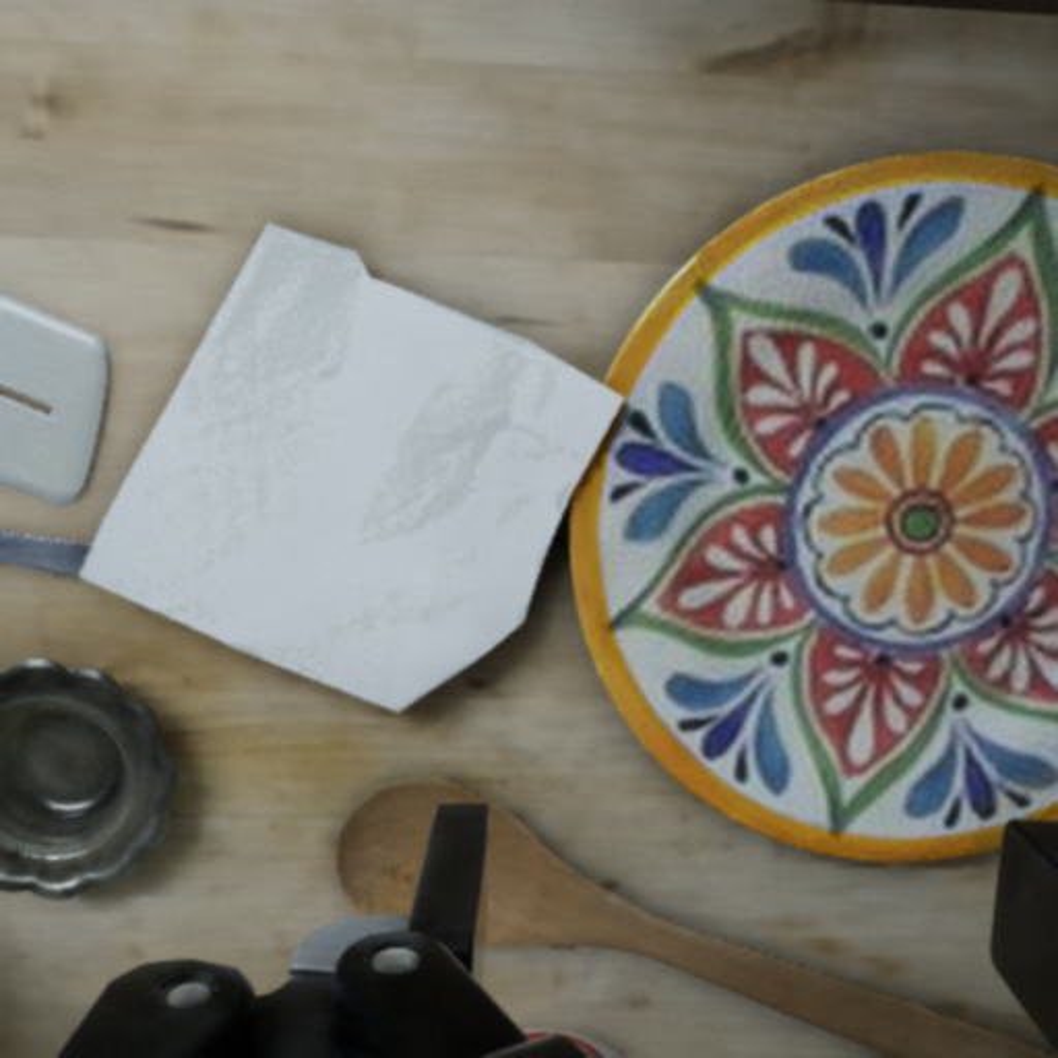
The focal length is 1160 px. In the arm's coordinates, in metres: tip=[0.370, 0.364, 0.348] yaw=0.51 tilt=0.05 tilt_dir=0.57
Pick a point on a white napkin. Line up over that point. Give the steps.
White napkin: pixel (366, 447)
Where the gripper would land: (571, 521)
Gap right in the picture ≈ -0.075 m
Gap up in the picture ≈ 0.024 m
Picture right, in the arm's axes = (cos(yaw), sin(yaw)) = (cos(0.51), sin(0.51)) = (0.873, 0.488)
Picture up, in the arm's axes = (-sin(yaw), cos(yaw)) = (-0.488, 0.873)
Move = gap right × picture right + gap up × picture up = -0.075 × (0.873, 0.488) + 0.024 × (-0.488, 0.873) = (-0.077, -0.016) m
New position = tip + move = (0.370, 0.364) + (-0.077, -0.016) = (0.293, 0.348) m
Length of the move = √((-0.077)² + (-0.016)²) = 0.079 m
Already lined up (within 0.02 m)? 0.079 ≥ 0.02, so no
